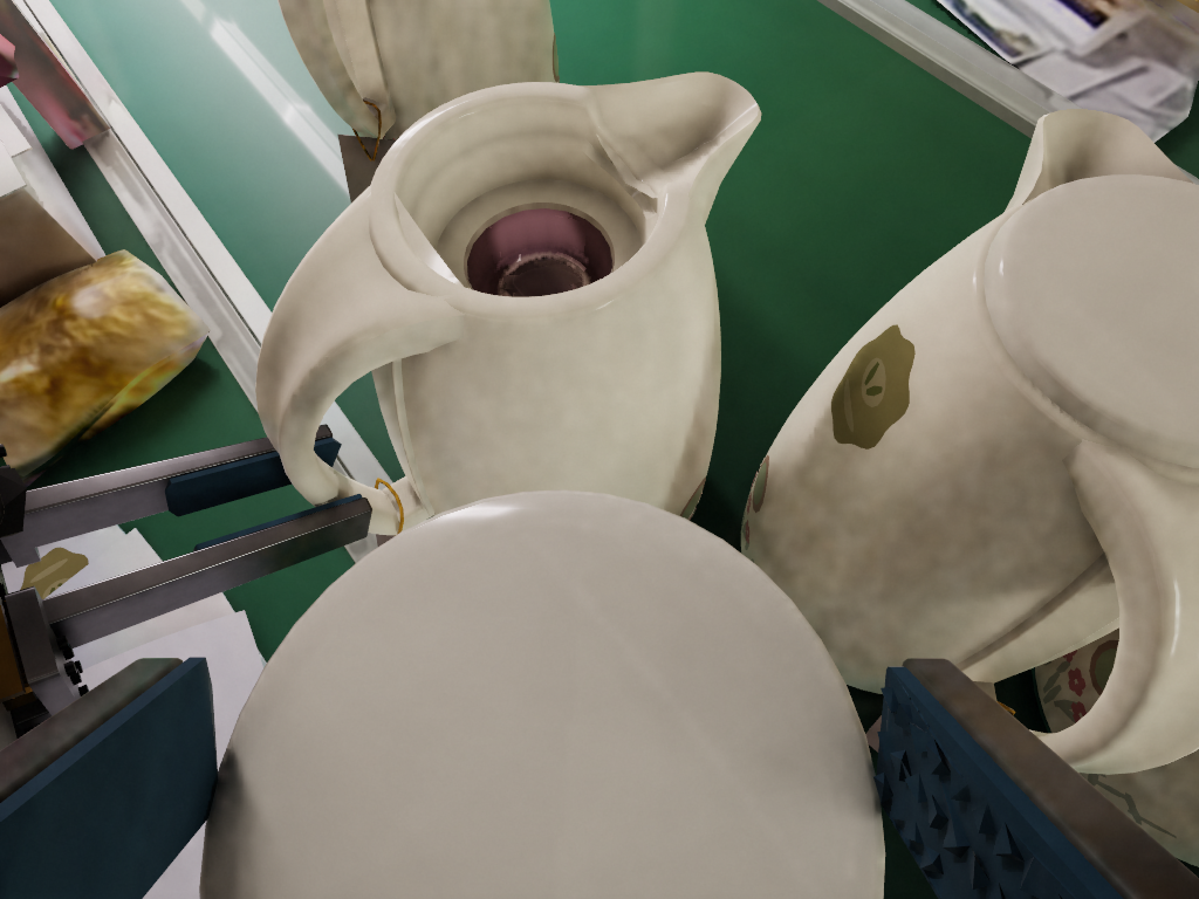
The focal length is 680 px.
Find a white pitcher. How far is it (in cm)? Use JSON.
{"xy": [481, 297], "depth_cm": 17.2}
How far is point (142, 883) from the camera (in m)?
0.072
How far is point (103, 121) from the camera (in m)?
0.494
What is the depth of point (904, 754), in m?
0.078
